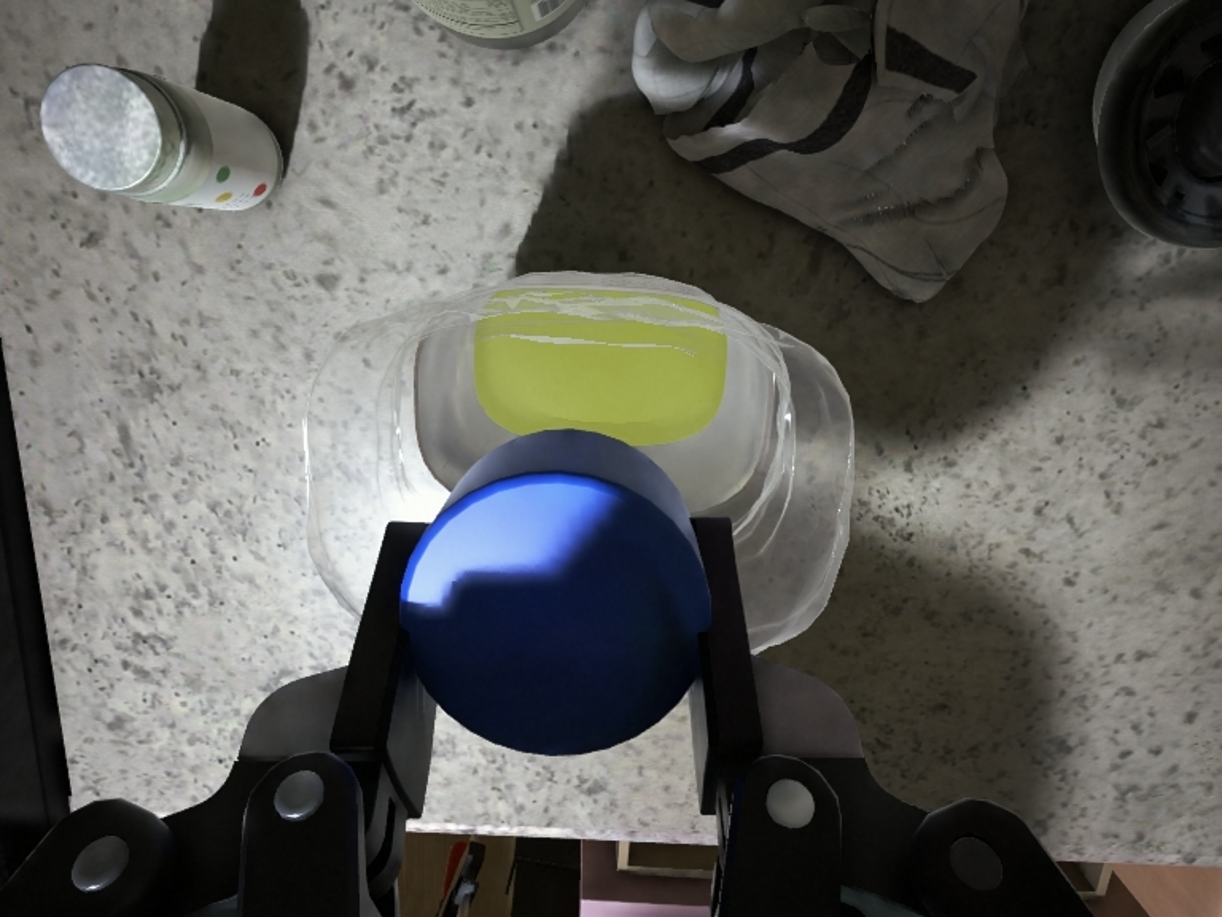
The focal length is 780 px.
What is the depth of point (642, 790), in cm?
46.8
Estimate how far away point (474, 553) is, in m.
0.101
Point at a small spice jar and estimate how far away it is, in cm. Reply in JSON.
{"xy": [245, 177], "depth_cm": 33.0}
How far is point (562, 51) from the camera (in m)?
0.354
